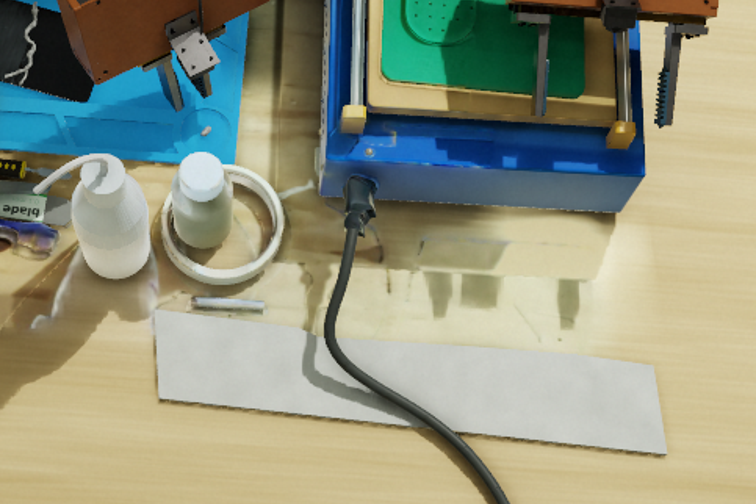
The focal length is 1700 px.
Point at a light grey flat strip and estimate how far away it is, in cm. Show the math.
Location: (450, 388)
Edge pixels: (497, 436), (506, 349)
Size in pixels = √((506 − 497)² + (436 − 349)²) = 87 px
Actual size ≈ 7.4 cm
Depth = focal length × actual size / size in pixels = 1700 × 7.4 / 87 = 144.6 cm
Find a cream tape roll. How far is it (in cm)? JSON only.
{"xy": [265, 190], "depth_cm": 141.9}
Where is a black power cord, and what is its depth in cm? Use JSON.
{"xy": [451, 434], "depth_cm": 136.5}
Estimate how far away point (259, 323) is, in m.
1.393
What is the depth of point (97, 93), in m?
1.456
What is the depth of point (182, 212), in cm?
134.8
